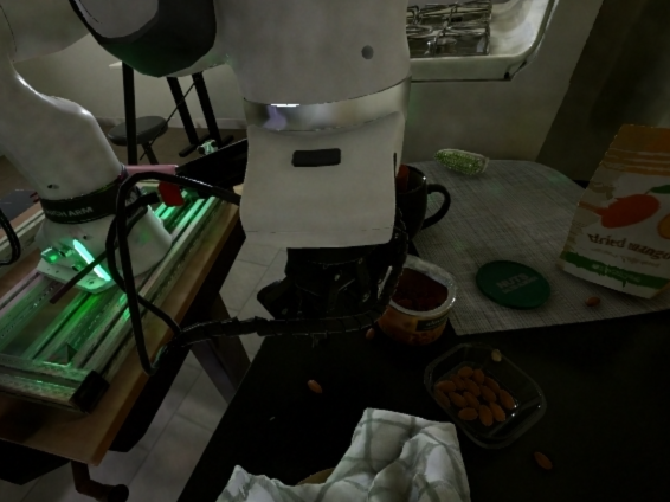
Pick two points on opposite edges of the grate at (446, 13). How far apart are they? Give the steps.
True size ~ 24.1 cm
Opposite edges: (415, 16), (492, 9)
Apparent size = sqrt((492 - 415)**2 + (16 - 9)**2) = 77 px
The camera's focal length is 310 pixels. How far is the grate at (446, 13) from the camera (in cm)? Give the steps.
Distance = focal length * true size / apparent size = 310 * 24.1 / 77 = 97.0 cm
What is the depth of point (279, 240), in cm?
12.8
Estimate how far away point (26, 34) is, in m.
0.316
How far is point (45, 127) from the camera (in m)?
0.342
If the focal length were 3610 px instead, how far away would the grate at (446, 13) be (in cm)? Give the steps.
Distance = focal length * true size / apparent size = 3610 * 24.1 / 77 = 1129.9 cm
